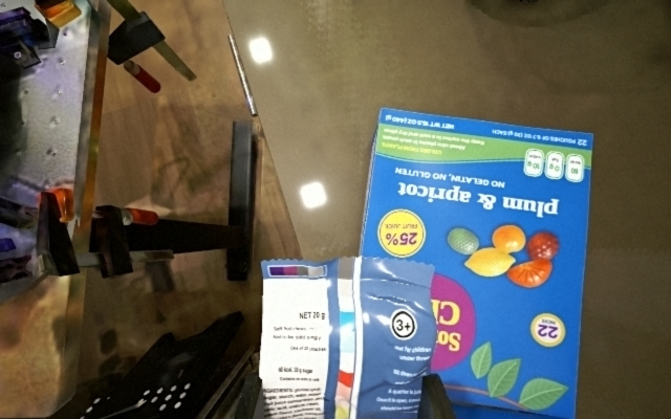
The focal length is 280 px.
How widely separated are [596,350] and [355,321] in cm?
29.6

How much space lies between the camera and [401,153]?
0.220 m

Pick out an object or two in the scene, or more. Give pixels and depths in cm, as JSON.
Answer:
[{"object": "blue snack packet", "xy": [355, 316], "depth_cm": 10.5}]

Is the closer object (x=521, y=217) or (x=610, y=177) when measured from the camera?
(x=521, y=217)

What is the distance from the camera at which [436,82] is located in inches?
11.22

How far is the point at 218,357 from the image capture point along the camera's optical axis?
2.956ft

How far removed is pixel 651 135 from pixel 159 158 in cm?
145.6

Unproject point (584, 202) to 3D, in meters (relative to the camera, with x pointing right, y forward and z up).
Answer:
(0.191, 0.211, 0.005)

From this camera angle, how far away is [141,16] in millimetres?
416

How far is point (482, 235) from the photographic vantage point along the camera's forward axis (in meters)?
0.213

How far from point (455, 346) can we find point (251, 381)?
162mm

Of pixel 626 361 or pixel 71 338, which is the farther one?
pixel 71 338

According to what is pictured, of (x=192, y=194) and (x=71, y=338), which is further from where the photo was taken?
(x=192, y=194)

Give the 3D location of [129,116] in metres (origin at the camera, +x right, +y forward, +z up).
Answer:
(-0.929, 1.241, 0.419)

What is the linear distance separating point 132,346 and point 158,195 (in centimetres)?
63.9

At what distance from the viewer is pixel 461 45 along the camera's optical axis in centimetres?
28.9

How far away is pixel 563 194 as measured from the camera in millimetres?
212

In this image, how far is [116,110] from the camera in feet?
4.083
